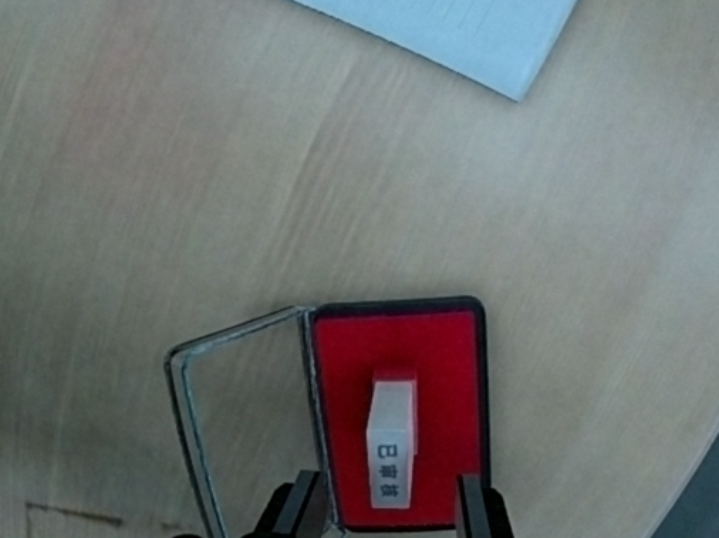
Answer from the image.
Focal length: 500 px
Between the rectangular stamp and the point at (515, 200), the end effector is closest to the rectangular stamp.
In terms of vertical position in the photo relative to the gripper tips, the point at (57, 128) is further up.
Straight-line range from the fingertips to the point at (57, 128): 251 millimeters.
